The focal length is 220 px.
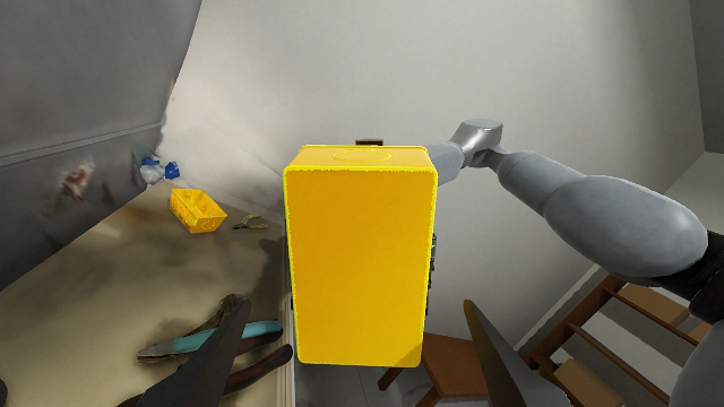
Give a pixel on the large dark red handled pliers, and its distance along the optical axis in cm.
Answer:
[255,373], 29.4 cm

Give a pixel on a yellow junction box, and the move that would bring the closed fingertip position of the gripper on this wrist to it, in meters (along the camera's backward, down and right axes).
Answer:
(353,202), offset (0.020, -0.037, -0.001)

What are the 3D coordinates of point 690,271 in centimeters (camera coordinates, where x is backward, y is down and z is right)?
(-24.2, 7.4, 35.6)

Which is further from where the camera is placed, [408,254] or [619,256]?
[619,256]

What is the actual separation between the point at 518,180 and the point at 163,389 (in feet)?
1.65

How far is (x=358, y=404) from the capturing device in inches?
48.79

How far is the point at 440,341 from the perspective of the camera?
140.0 centimetres

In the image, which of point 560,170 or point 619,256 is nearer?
point 619,256

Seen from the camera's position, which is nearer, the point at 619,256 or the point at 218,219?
the point at 619,256

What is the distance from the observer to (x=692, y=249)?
232mm

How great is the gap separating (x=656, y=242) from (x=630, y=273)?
4.7 centimetres

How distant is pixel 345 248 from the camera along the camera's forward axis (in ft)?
0.29

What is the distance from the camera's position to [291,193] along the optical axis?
0.273 feet

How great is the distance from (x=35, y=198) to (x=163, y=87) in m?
0.33

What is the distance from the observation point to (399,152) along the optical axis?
0.347 ft

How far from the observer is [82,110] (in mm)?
324

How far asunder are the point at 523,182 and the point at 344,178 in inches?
17.40

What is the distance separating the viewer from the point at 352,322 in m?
0.10

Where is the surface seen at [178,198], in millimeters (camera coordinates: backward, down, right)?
(-472, -11, -388)
